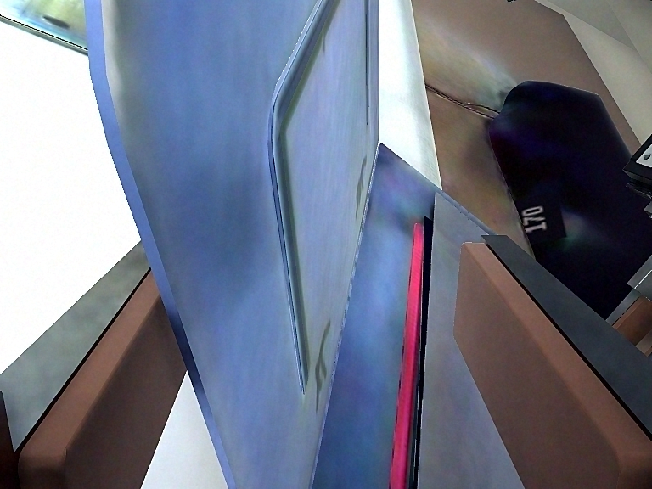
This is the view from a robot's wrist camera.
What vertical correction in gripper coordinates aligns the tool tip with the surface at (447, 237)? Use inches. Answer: Down: 2.0 inches
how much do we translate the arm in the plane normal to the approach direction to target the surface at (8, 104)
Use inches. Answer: Left: 4.4 inches and up: 0.5 inches
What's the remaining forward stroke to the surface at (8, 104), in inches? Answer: 5.5 inches
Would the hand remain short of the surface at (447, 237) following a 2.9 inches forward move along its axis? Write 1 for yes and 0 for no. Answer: 1
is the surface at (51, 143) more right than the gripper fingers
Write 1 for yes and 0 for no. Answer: 0
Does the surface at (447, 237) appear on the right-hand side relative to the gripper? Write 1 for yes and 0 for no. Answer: 1
